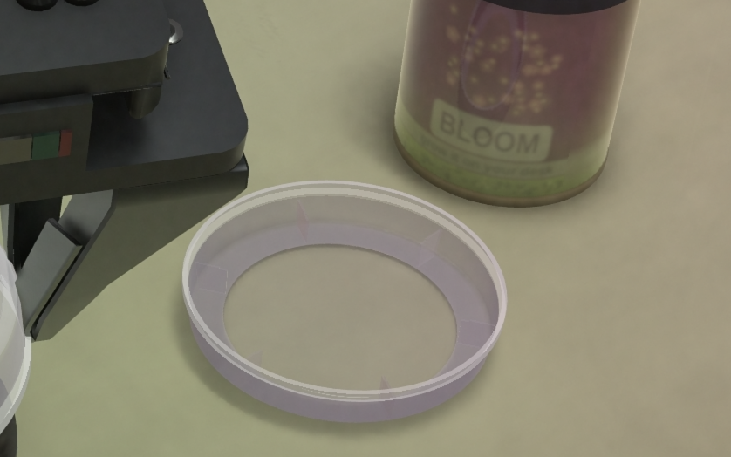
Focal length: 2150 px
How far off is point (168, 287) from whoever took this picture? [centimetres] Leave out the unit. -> 49.3
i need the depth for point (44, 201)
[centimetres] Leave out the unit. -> 36.7
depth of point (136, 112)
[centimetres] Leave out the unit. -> 29.6
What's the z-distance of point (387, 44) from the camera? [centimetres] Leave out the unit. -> 57.8
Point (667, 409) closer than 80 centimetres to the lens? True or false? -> True.
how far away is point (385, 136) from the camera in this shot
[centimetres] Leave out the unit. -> 54.6
